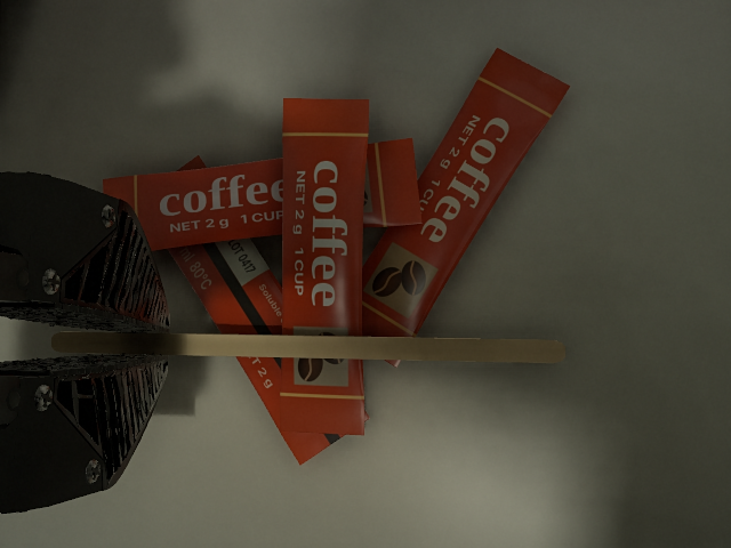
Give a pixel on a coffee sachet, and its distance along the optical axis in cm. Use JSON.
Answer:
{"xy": [492, 136], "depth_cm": 20.6}

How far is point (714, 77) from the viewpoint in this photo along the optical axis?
8.05 inches

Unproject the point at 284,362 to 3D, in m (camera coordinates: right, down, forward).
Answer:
(-0.023, 0.026, 0.203)

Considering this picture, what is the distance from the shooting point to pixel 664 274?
0.200m

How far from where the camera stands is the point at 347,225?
0.199m

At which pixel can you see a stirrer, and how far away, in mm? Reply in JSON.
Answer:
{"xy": [211, 346], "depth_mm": 189}

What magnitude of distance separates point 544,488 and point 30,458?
13.5 cm

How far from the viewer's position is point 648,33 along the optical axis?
20.9cm

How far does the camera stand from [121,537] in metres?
0.214

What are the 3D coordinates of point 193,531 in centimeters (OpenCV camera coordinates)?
(-5.2, 7.8, 21.1)

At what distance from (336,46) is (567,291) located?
10.5cm

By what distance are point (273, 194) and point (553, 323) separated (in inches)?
3.57

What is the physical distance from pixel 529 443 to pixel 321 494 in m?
0.063

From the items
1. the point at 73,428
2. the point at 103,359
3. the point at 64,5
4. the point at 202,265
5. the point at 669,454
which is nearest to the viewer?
the point at 73,428

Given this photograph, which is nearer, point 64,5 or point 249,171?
point 249,171

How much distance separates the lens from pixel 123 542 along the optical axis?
0.700ft

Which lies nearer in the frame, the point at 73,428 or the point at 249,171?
the point at 73,428

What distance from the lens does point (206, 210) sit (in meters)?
0.211

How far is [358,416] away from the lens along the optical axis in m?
0.200
